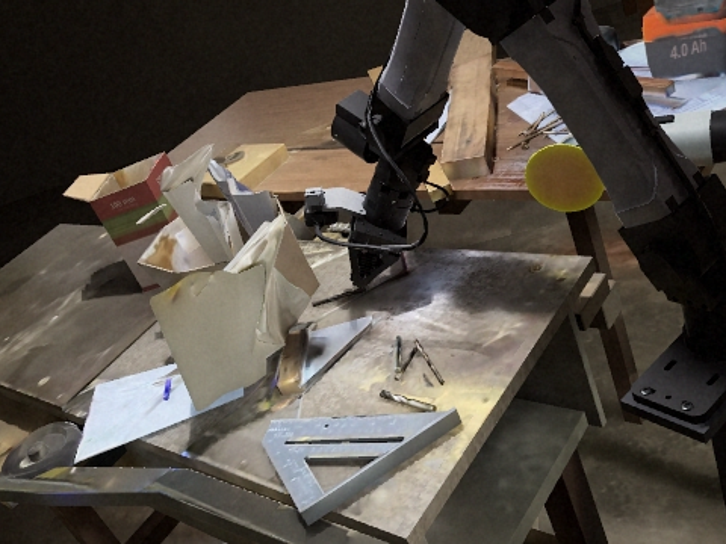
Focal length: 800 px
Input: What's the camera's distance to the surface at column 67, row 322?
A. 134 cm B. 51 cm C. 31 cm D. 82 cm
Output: A
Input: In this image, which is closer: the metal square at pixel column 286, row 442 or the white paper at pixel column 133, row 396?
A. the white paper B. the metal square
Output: B
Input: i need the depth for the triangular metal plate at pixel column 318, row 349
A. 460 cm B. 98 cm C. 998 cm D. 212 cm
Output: B
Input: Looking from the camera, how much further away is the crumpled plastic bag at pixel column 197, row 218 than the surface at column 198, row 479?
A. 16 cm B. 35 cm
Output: A
